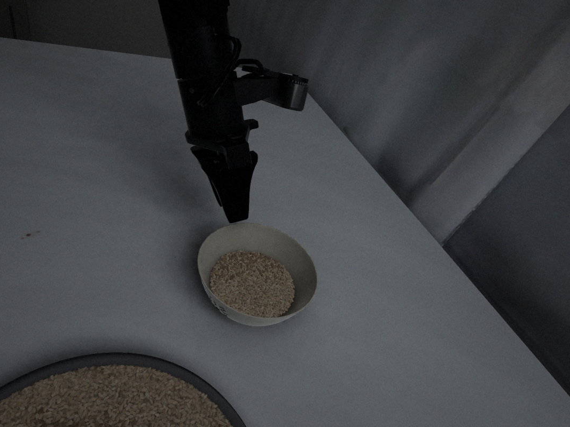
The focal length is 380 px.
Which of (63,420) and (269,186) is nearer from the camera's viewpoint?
(63,420)

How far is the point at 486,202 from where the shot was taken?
22.51 inches

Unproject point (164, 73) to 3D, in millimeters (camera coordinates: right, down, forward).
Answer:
(-259, -301, 799)

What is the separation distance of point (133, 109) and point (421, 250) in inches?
21.08

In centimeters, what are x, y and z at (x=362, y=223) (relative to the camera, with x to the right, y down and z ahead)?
(11.9, 1.5, 59.3)

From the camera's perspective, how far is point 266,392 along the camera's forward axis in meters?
0.351

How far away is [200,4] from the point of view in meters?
0.299

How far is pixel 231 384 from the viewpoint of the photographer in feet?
1.137

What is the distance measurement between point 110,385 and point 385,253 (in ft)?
1.294

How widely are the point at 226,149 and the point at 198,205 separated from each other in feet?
0.732

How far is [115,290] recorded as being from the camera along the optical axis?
1.254ft

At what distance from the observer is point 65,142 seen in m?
0.536

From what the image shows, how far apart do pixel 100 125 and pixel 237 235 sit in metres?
0.334

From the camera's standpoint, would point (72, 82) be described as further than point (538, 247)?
Yes

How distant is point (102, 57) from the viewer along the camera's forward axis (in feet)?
2.537

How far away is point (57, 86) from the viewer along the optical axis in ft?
2.104

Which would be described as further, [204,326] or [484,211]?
[484,211]
